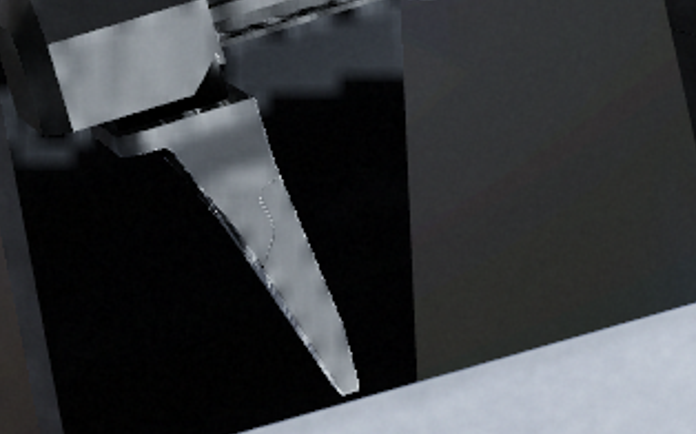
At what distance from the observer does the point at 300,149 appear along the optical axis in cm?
163.3

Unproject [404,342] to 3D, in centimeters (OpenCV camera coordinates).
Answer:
(2.2, 4.8, 177.3)

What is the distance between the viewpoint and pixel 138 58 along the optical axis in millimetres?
925

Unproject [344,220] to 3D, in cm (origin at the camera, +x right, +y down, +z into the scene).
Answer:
(-0.1, 0.1, 168.3)

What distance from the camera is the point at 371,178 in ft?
5.454

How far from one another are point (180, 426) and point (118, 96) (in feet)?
2.831

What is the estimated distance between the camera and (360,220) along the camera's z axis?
5.531 ft

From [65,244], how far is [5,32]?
2.310 feet

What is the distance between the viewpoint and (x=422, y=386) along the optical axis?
127.8cm

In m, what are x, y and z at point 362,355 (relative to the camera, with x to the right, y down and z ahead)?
(0.006, 0.053, 1.773)

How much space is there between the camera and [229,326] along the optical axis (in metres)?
1.726

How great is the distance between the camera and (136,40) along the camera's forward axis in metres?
0.925

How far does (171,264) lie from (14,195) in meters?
0.067

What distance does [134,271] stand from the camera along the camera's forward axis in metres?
1.673

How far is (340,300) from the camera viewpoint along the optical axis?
1.732 metres
